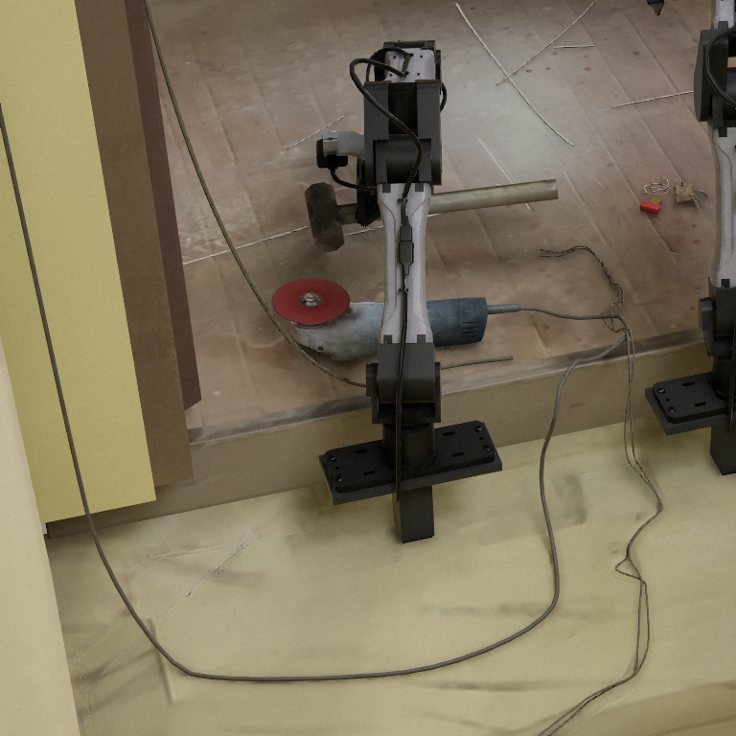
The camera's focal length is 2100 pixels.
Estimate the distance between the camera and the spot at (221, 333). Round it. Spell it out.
Nine feet.
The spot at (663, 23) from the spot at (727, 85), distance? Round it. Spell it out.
Three feet.
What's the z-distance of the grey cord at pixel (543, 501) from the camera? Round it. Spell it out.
Nine feet.
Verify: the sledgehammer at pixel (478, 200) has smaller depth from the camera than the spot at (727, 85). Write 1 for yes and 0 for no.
0
